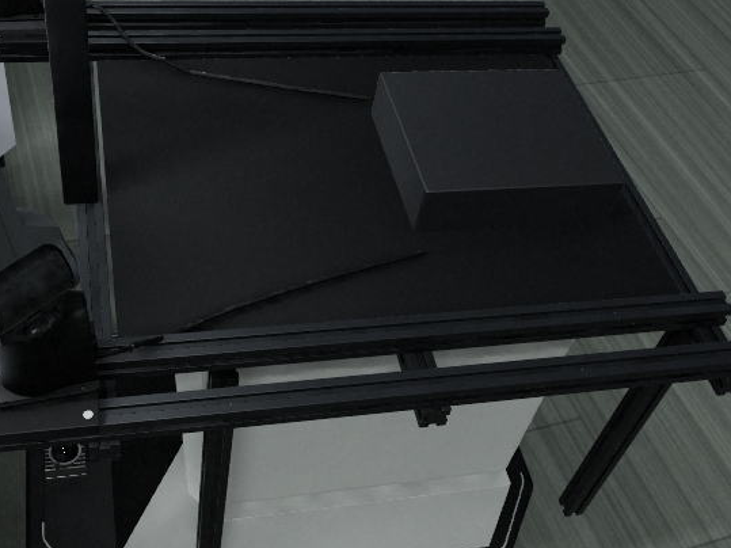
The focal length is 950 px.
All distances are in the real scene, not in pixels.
The spot at pixel (x=267, y=213) and the spot at pixel (x=628, y=210) sit about 0.5 meters from each other.
Looking through the camera, the spot at pixel (x=628, y=210) is about 1.2 meters away.
The spot at pixel (x=312, y=16) and the spot at pixel (x=224, y=164) sit about 0.3 meters from each other.
Between the spot at pixel (x=267, y=213) and the spot at pixel (x=144, y=10), the one that comes first in depth is the spot at pixel (x=267, y=213).
